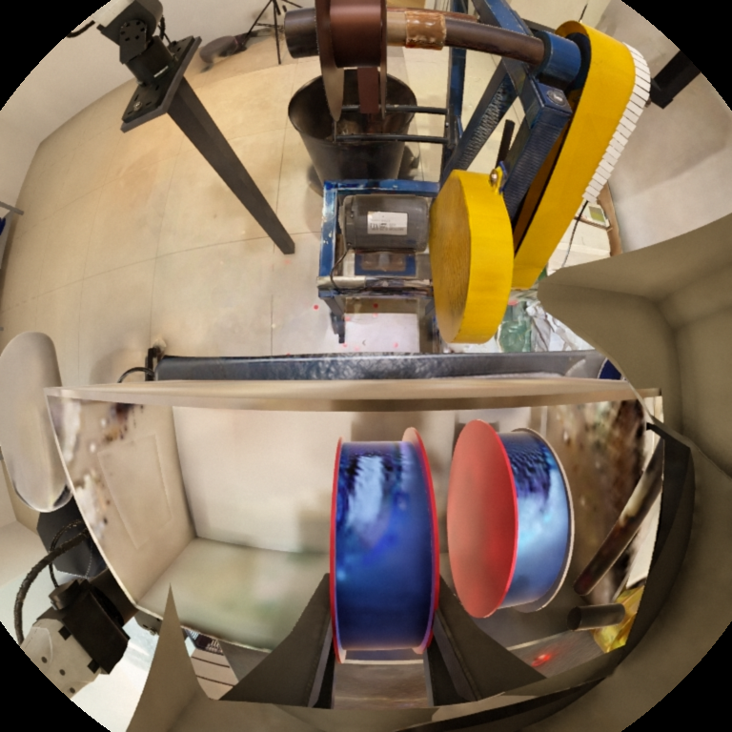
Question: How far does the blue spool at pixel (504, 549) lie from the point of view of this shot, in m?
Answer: ~0.088 m

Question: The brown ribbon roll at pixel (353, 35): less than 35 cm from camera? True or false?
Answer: True

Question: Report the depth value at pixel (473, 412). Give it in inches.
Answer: ~7.0 in

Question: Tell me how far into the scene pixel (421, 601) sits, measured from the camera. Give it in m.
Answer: ~0.068 m

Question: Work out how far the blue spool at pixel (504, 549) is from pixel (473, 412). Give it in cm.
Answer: ~9.8 cm

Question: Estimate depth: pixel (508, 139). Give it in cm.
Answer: ~39.2 cm

